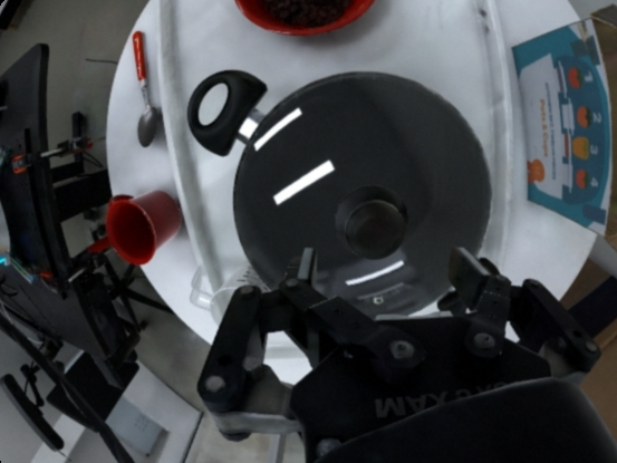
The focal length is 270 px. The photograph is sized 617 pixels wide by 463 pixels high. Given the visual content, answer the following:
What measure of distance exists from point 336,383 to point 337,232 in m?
0.159

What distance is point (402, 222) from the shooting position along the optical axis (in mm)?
187

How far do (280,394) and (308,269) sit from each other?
6.6 centimetres

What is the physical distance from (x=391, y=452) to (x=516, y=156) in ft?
1.357

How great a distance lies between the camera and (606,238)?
16.4 centimetres

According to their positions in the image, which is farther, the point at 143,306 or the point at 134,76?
the point at 143,306

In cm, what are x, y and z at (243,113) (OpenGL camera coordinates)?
(-5.8, 10.3, -21.9)

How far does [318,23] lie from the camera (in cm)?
24.7

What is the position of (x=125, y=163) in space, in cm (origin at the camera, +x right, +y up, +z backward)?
(-29.1, 10.7, -35.6)

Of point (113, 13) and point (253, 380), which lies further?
point (113, 13)

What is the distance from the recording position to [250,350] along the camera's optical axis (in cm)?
8.2

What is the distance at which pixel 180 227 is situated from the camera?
0.381m

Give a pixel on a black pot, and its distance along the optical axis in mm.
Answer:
(241, 117), 222 mm

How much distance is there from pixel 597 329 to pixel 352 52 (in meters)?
0.965

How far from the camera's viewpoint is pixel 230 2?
259 mm

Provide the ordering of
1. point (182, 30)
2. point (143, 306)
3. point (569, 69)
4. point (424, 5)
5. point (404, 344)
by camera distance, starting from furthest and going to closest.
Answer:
point (143, 306), point (182, 30), point (424, 5), point (569, 69), point (404, 344)

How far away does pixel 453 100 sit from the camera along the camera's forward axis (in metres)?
0.282

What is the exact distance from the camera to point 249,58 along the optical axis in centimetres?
28.9

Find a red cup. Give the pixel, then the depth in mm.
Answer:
[152, 212], 311 mm

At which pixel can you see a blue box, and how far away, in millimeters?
(588, 117), 156 millimeters
